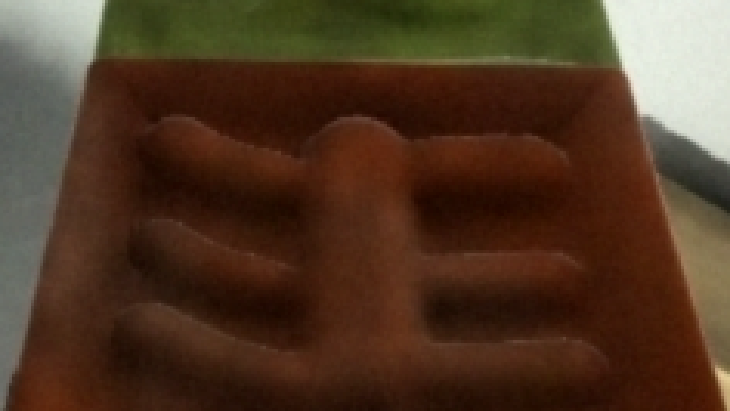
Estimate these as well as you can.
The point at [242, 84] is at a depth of 133 mm.
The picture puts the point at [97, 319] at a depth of 111 mm.
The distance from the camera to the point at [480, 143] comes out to 127 mm.
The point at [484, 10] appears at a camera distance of 150 mm.
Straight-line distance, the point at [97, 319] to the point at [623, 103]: 54 mm.
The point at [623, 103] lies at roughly 131 mm from the camera.
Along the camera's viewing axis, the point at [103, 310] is 112 mm out.
